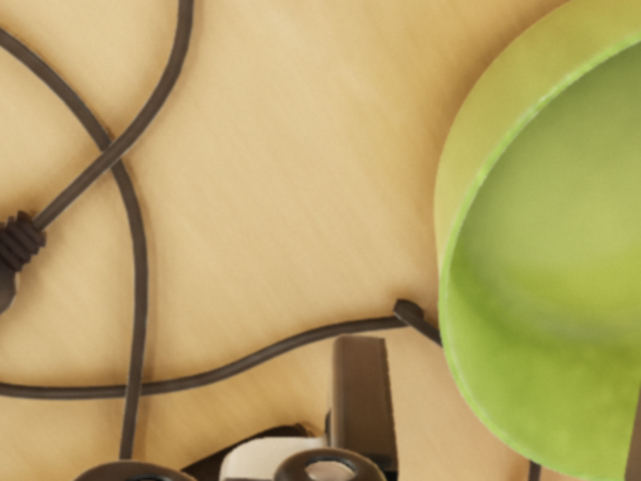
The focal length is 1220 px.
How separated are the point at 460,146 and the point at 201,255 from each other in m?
0.070

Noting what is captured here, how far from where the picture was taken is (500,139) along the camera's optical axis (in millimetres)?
235

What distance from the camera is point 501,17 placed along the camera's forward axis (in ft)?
0.887

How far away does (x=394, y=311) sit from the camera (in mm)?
302

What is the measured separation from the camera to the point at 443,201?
0.855ft

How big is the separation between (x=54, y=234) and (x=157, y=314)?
33 millimetres

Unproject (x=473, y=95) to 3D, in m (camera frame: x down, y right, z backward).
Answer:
(-0.031, 0.033, -0.266)

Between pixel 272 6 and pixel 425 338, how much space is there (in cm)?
9.8

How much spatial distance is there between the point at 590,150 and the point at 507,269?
0.119ft

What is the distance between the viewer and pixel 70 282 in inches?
11.39

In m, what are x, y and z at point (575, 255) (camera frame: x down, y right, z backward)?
(0.004, 0.064, -0.305)

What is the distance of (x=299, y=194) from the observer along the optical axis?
286mm

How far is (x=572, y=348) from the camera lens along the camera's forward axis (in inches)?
12.32

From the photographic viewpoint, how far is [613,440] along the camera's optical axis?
0.292 metres

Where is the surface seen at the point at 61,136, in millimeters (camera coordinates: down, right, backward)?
(-23, -57, -270)

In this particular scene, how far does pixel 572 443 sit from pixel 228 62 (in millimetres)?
119

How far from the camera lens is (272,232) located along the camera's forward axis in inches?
11.43
